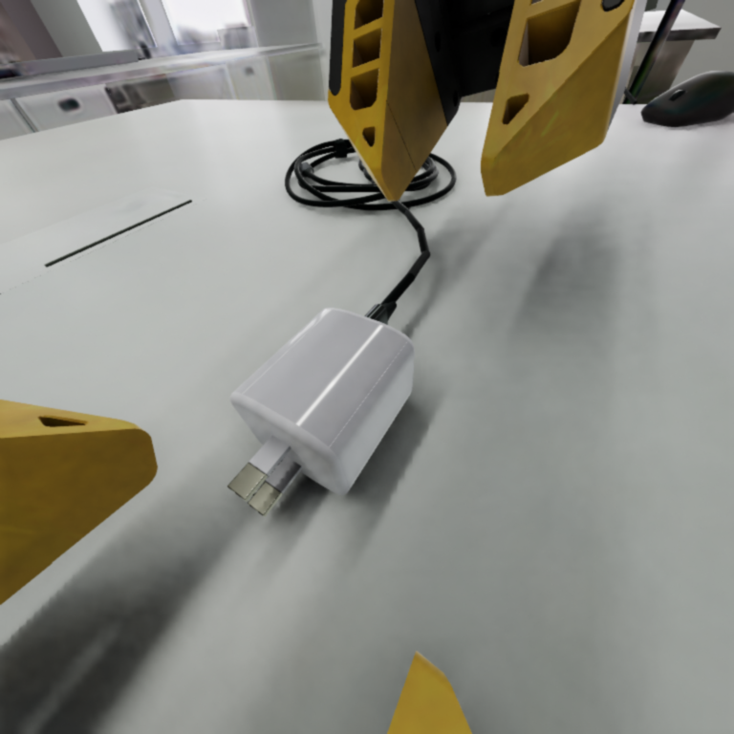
Which object lies further away from the lens, the white charger adapter seen at <357, 384> or the black computer mouse seen at <702, 97>? Answer: The black computer mouse
Camera-to-surface at <651, 174> range? Answer: 24 cm
Relative to the camera, is the surface at <394, 442> nearer than the surface at <445, 610>? Yes or no? Answer: No
